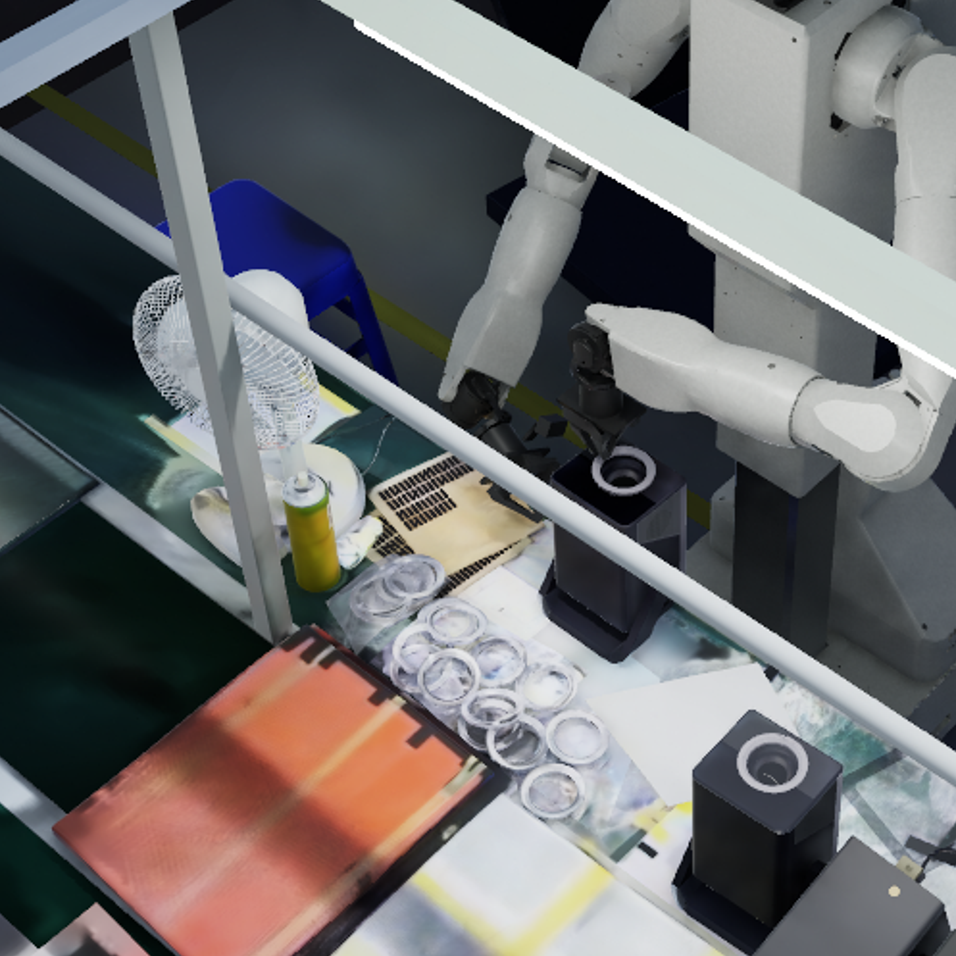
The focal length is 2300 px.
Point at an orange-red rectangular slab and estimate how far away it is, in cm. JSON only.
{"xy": [197, 851], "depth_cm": 294.0}
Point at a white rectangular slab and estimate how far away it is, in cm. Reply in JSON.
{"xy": [491, 912], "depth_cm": 290.0}
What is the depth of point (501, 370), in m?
3.314
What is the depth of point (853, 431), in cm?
270.7
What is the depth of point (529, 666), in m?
3.181
